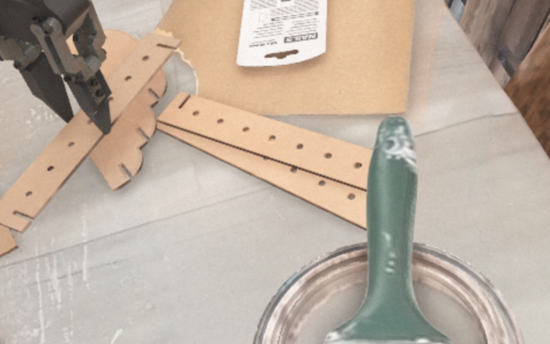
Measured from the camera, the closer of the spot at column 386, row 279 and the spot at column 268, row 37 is the spot at column 386, row 279.
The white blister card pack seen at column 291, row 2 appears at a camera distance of 66.2 cm.
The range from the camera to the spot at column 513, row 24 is 109.7 cm.
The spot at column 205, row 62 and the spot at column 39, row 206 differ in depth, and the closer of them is the spot at column 39, row 206.
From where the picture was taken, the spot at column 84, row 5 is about 47.0 cm away.
